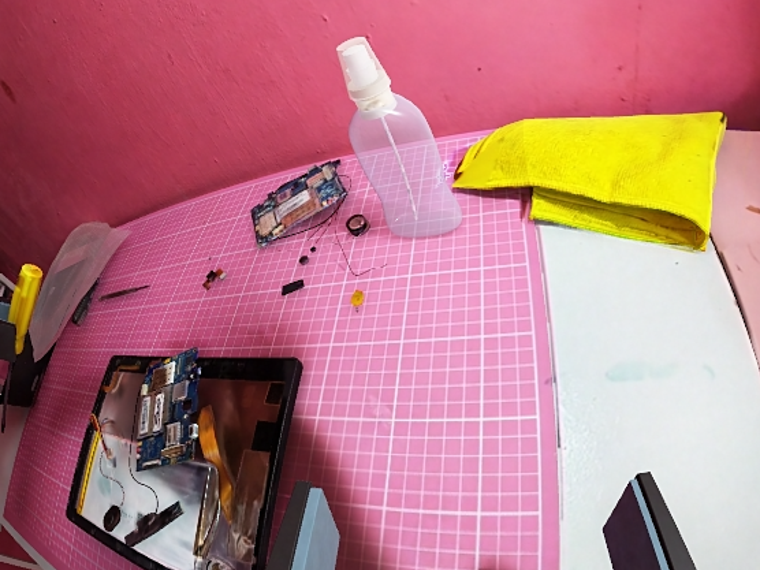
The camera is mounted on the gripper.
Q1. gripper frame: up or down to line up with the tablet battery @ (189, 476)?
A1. Down.

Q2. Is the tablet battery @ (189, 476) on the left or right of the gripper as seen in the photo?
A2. Left.

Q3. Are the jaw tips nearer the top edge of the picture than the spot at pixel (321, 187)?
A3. No.

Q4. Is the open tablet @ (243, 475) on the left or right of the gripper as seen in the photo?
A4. Left.

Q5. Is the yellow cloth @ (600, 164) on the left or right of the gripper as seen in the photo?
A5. Right.

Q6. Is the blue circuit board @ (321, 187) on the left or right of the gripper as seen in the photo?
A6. Left.

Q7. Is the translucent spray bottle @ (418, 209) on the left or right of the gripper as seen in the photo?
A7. Left.

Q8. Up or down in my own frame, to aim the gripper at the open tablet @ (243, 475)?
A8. Down.

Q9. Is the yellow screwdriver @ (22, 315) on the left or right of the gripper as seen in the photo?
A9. Left.

